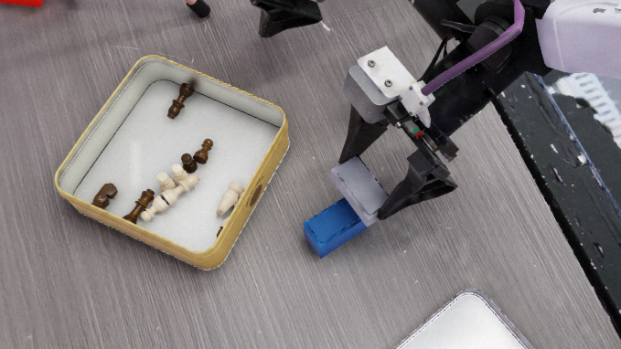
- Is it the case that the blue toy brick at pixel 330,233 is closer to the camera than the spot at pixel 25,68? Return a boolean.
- True
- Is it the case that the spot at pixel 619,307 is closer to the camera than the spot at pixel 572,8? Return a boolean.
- False
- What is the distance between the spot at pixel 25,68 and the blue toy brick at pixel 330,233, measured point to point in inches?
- 16.7 inches
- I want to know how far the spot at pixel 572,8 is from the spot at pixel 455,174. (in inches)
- 13.0 inches
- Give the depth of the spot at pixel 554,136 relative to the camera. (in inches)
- 29.5 inches
